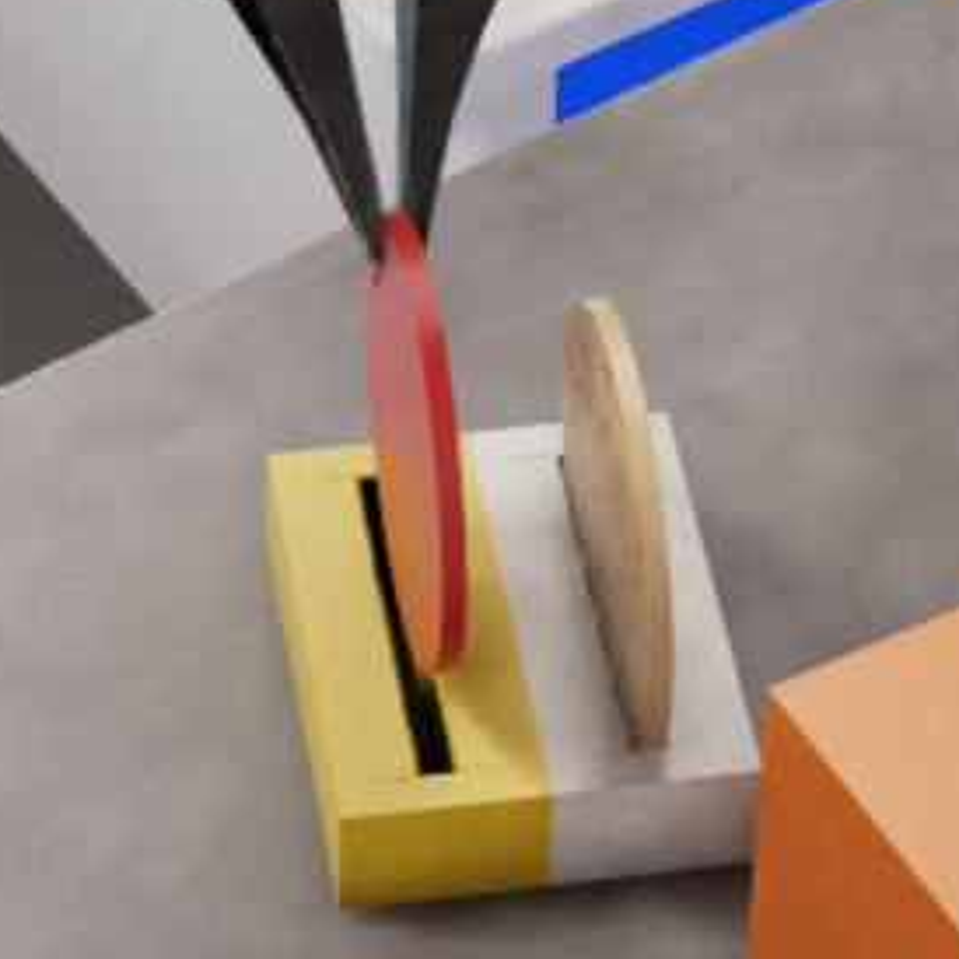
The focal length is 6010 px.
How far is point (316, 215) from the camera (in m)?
2.207
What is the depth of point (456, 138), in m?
2.042
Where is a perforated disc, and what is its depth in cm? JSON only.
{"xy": [603, 418], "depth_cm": 145.7}
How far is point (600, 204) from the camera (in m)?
1.650
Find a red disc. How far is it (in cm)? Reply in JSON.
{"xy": [414, 383], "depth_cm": 141.0}
